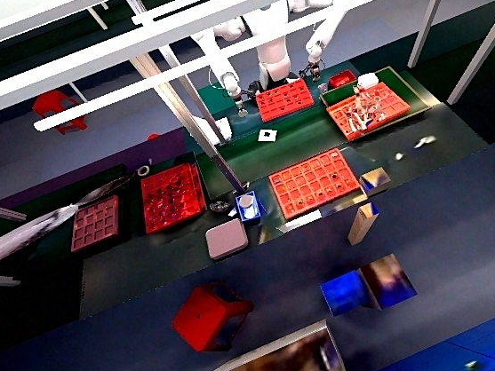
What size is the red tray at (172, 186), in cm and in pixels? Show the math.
True span ≈ 33.5 cm
Edges: (144, 207), (195, 188)
Span in pixels = sqrt((195 - 144)^2 + (207 - 188)^2) = 54 px
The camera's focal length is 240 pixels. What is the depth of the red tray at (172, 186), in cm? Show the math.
Distance = focal length * true span / span in pixels = 240 * 33.5 / 54 = 148.9 cm
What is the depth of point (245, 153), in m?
1.65
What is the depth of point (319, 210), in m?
1.36
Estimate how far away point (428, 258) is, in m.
1.80
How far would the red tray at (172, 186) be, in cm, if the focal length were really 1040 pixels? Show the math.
Distance = focal length * true span / span in pixels = 1040 * 33.5 / 54 = 645.2 cm
